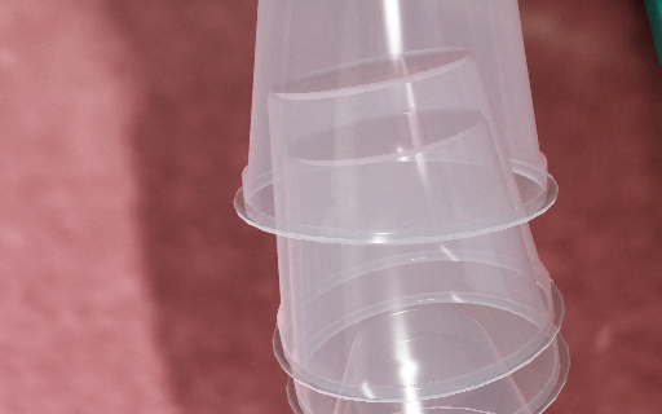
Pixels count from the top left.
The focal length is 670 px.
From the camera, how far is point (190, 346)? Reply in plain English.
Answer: The depth is 128 mm.
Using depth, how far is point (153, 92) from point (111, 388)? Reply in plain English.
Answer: Looks like 65 mm.
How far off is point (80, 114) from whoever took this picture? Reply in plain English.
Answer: Point (80, 114) sits about 107 mm away.
